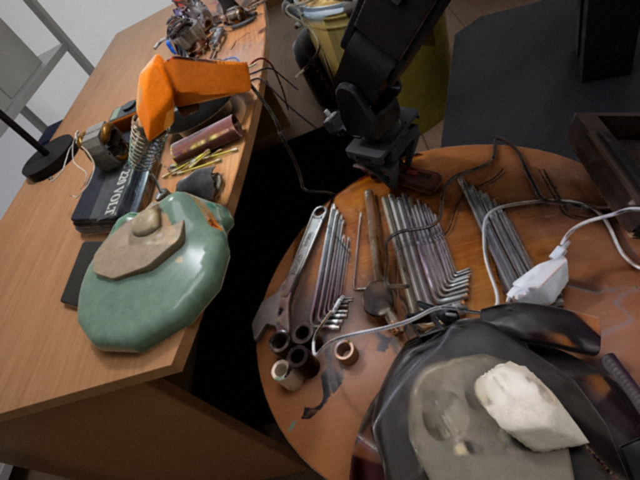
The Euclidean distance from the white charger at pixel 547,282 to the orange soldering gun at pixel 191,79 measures 43.0 cm.
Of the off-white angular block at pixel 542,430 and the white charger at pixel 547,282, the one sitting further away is the white charger.
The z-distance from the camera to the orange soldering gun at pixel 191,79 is 43.5 cm.
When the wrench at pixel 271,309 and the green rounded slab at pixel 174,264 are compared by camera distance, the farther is the wrench.
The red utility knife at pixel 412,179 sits 61.9 cm from the camera.
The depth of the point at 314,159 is 142.2 cm.
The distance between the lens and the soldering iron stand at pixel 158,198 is 55.5 cm.
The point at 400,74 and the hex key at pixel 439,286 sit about 25.8 cm from each other.
